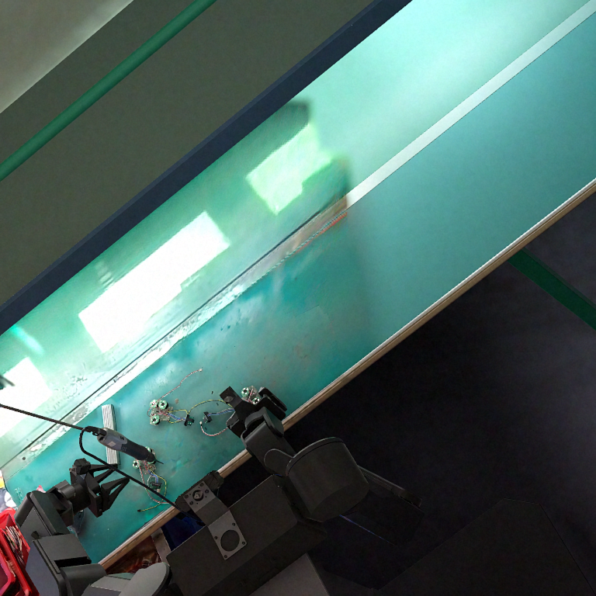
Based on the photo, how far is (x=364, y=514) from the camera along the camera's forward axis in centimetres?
396.6

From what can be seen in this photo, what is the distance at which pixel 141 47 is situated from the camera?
11.544ft

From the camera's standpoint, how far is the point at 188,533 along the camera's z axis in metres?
4.804

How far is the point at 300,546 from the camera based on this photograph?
3.900 m

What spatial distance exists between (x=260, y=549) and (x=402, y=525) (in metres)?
0.408

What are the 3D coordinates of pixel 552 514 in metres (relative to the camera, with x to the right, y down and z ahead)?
(0.564, 0.480, 4.739)

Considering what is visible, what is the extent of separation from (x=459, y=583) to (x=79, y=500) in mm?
871

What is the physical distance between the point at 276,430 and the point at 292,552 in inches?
17.64

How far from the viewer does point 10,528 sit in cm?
475.1

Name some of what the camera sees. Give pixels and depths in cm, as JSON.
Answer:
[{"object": "circuit board", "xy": [159, 410], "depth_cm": 465.3}]

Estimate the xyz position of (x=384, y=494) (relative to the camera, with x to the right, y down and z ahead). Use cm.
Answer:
(16.2, 36.9, 402.3)

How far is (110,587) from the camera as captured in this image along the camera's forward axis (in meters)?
4.082

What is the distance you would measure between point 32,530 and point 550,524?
1.128 meters

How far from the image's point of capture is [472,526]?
4764 mm

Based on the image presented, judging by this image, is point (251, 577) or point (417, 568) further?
point (417, 568)

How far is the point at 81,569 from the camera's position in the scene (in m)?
4.269

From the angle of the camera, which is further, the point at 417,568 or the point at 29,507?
the point at 417,568

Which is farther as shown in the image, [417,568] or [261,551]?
[417,568]
